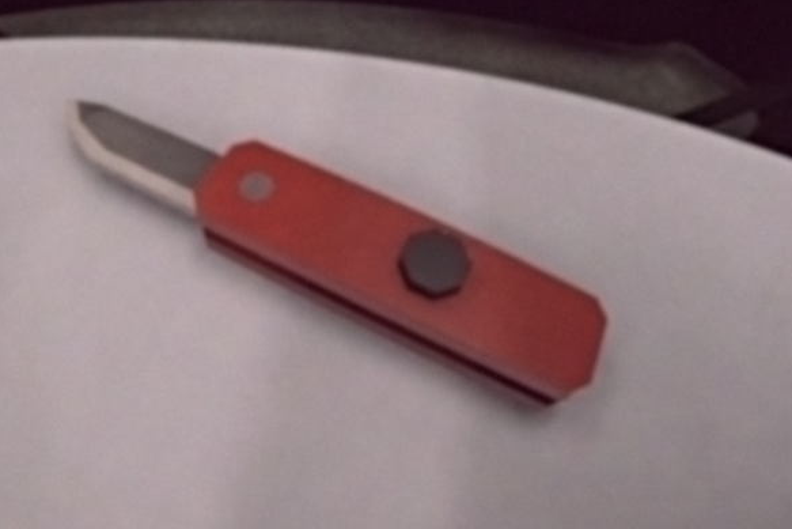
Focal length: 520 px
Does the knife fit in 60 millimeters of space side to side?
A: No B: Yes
B
